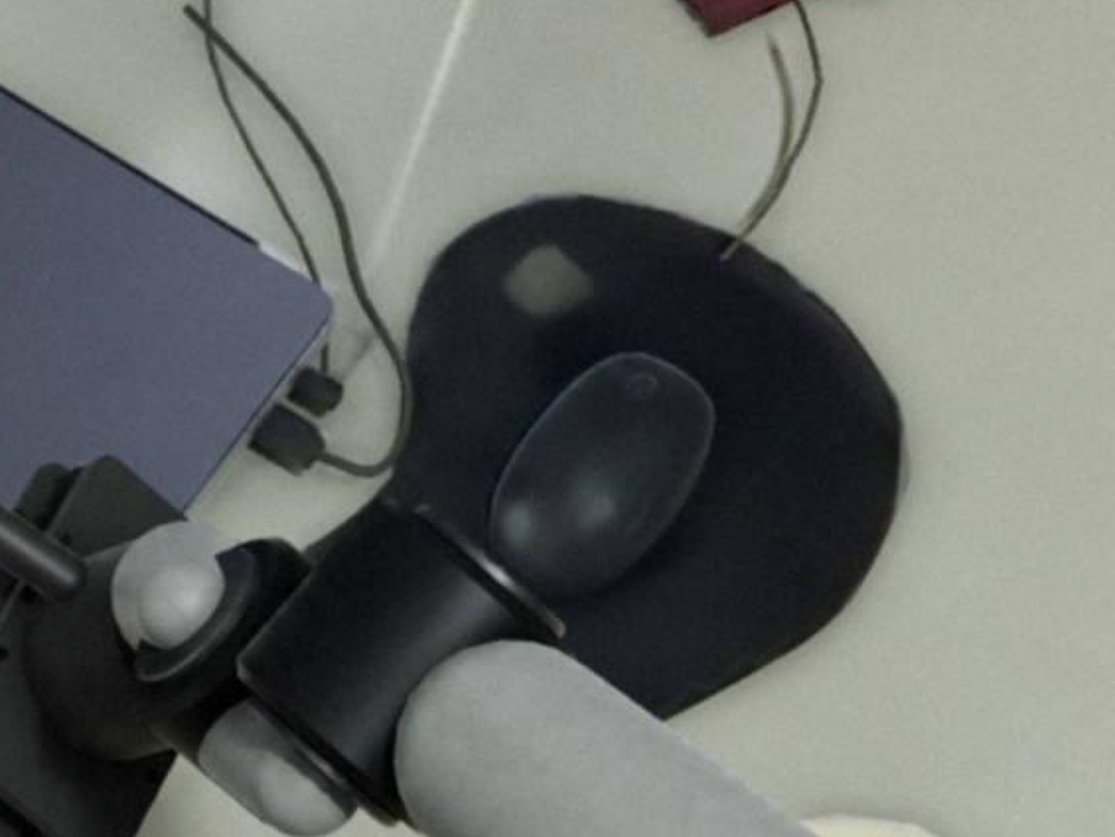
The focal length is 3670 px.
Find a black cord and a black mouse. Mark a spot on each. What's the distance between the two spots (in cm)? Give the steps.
Black cord: at (342, 222), depth ≈ 128.5 cm
Black mouse: at (569, 537), depth ≈ 121.0 cm
Difference in the image plane ≈ 13.5 cm
Depth difference = 128.5 - 121.0 = 7.5 cm
Total distance = √(difference in the image plane² + depth difference²) = √(13.5² + 7.5²) = 15.4 cm
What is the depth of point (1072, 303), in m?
1.283
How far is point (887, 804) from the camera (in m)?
1.198
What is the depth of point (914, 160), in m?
1.309
